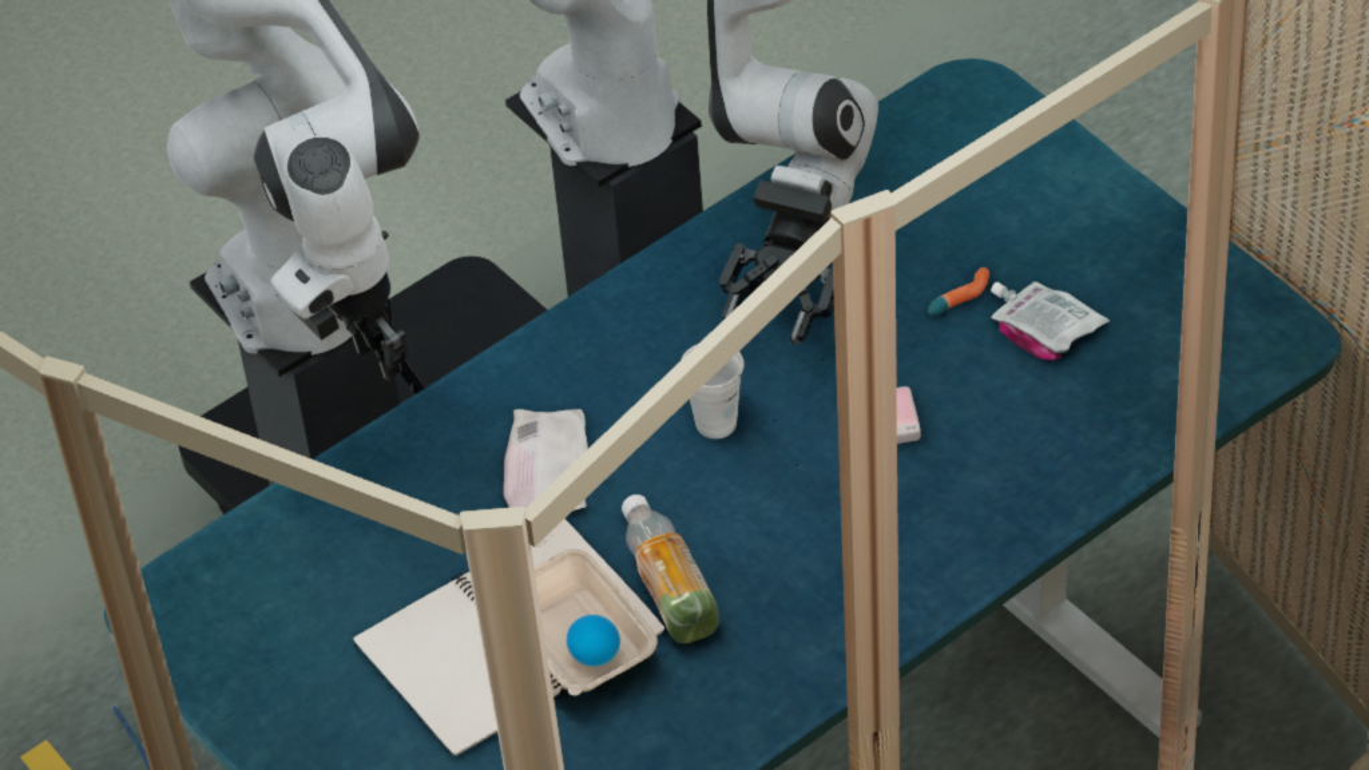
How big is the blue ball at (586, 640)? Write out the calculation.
True span ≈ 6.2 cm
Edge pixels: (565, 640), (619, 640)
Span in pixels = 619 − 565 = 54 px
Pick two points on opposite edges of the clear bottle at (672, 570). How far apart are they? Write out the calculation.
True span ≈ 6.5 cm
Edge pixels: (645, 584), (693, 560)
Span in pixels = √((693 − 645)² + (584 − 560)²) = 54 px
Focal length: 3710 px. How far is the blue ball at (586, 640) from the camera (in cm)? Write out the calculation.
Depth = focal length × true span / span in pixels = 3710 × 6.2 / 54 = 426.0 cm
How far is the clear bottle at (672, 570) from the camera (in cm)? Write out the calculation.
Depth = focal length × true span / span in pixels = 3710 × 6.5 / 54 = 446.6 cm
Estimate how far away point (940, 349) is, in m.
4.570
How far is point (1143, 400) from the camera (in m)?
4.496
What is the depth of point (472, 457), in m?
4.497
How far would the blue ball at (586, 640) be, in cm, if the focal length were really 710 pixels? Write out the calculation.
Depth = focal length × true span / span in pixels = 710 × 6.2 / 54 = 81.5 cm
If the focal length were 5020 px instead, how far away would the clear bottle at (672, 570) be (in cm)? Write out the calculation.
Depth = focal length × true span / span in pixels = 5020 × 6.5 / 54 = 604.3 cm
